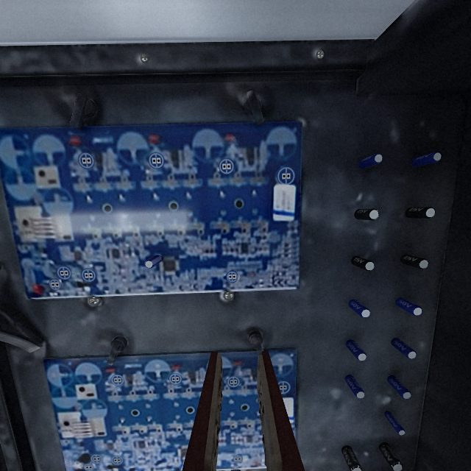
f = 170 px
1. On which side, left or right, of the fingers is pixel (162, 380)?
left
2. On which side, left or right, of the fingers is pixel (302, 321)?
right
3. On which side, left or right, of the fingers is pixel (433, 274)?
right
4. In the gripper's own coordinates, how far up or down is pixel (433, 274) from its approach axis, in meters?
0.047 up
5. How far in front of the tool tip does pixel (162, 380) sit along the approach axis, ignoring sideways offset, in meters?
0.016
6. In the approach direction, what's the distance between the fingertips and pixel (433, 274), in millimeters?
21
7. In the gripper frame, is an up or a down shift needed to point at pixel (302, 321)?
up
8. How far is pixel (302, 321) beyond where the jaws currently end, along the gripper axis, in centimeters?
2.0
